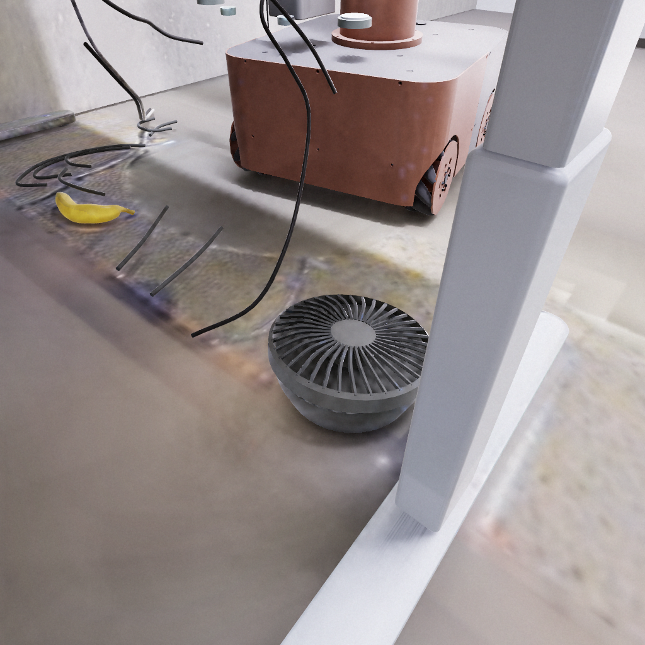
Work out whether the yellow banana @ column 71, row 213 or the floor fan @ column 383, row 354 is the more distant one.
Answer:
The yellow banana.
Tell me the distance from the viewpoint to the surface at column 222, row 368.
Answer:
25.6 inches.
As seen in the photo, which lies farther from the camera: the surface at column 51, row 171 or the surface at column 271, row 360?
Answer:
The surface at column 51, row 171.
State how much farther from the camera the surface at column 484, row 99 is than the surface at column 9, row 550.
Answer:
21.7 inches.
